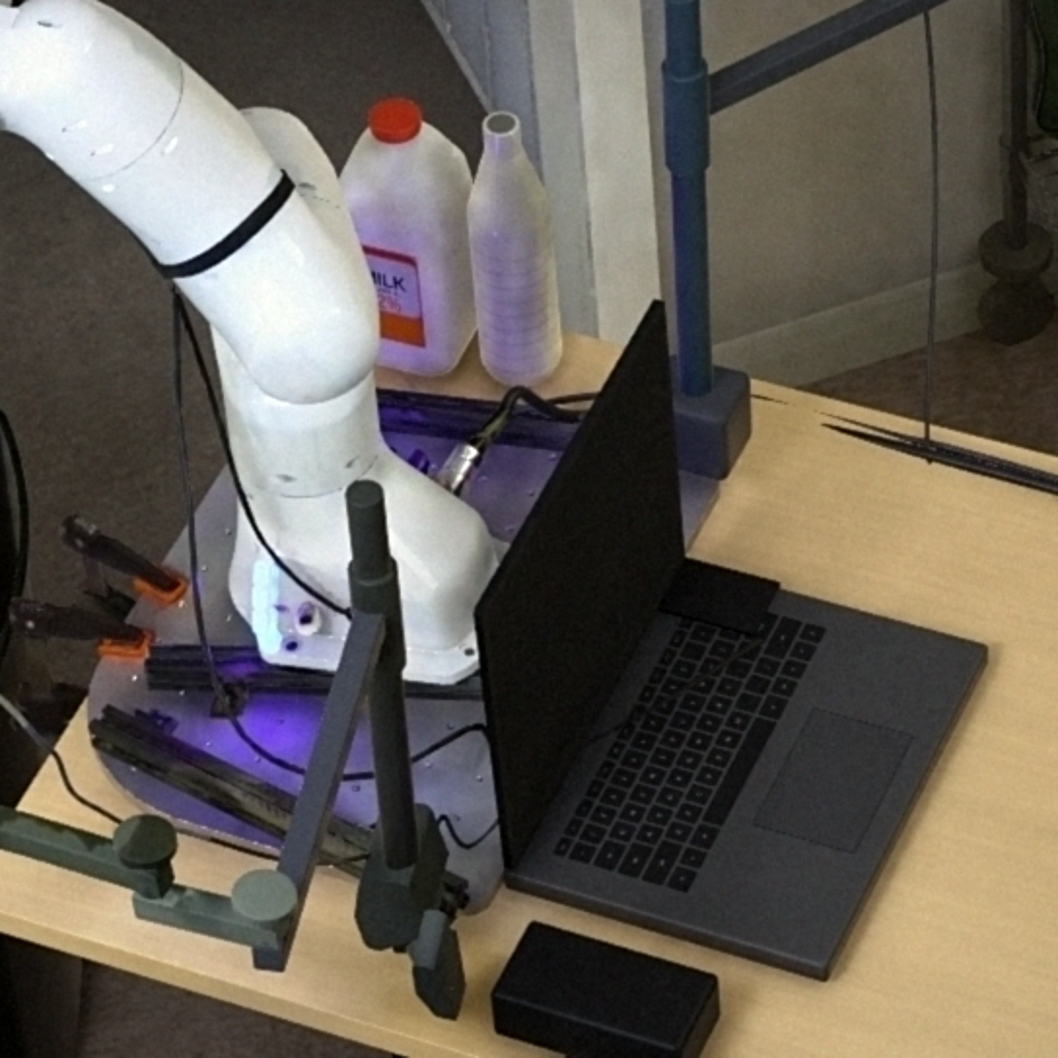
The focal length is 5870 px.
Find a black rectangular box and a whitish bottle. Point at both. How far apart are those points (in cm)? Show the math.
Black rectangular box: at (555, 994), depth ≈ 409.2 cm
Whitish bottle: at (508, 240), depth ≈ 447.3 cm
Difference across the image ≈ 53.1 cm
Depth difference = 447.3 - 409.2 = 38.1 cm
Distance = sqrt(difference across the image^2 + depth difference^2) = sqrt(53.1^2 + 38.1^2) = 65.4 cm
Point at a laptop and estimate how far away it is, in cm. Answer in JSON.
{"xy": [568, 650], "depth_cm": 421.1}
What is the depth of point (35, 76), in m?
3.959
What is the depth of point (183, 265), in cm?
408.1
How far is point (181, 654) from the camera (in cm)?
437.4
